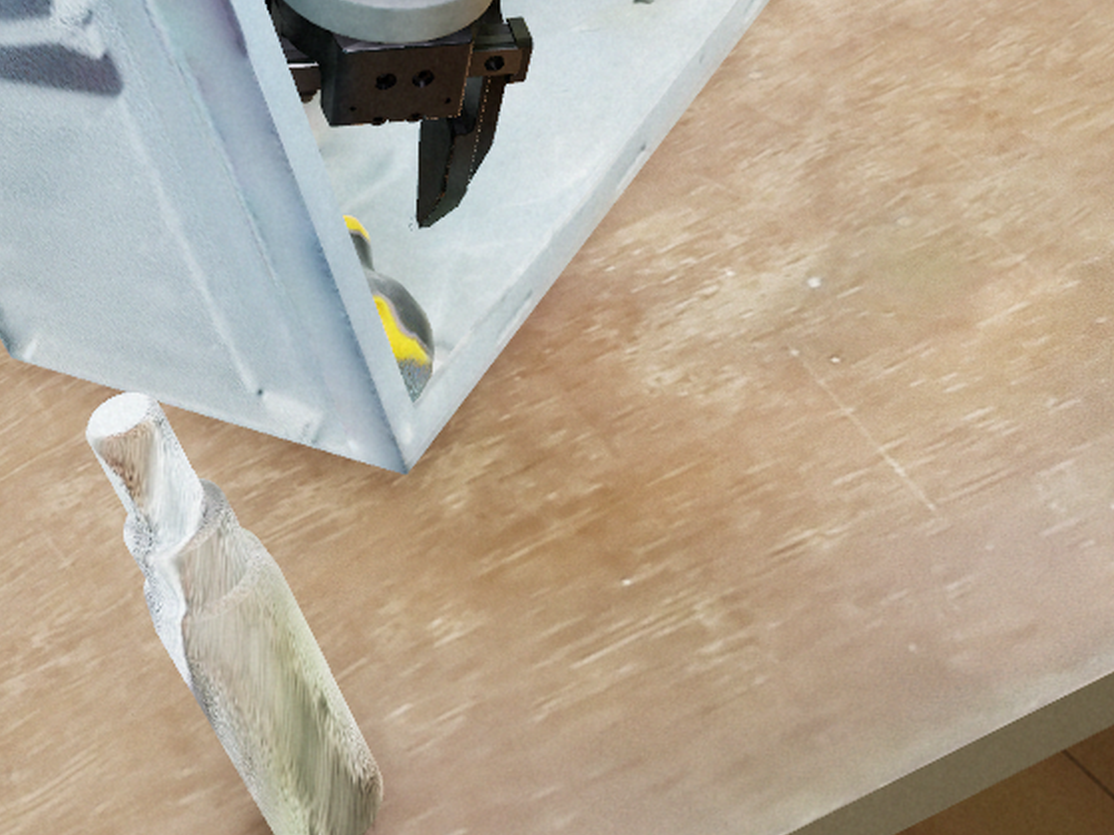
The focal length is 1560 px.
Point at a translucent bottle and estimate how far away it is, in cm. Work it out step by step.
Position in the image: (222, 660)
Edges: (169, 652), (290, 591)
Size in pixels = sqrt((290 - 169)^2 + (652 - 591)^2) = 136 px
True size ≈ 2.7 cm
Distance = focal length * true size / size in pixels = 1560 * 2.7 / 136 = 31.0 cm
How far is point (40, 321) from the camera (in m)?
0.506
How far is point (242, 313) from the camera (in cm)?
43.1
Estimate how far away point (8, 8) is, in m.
0.393
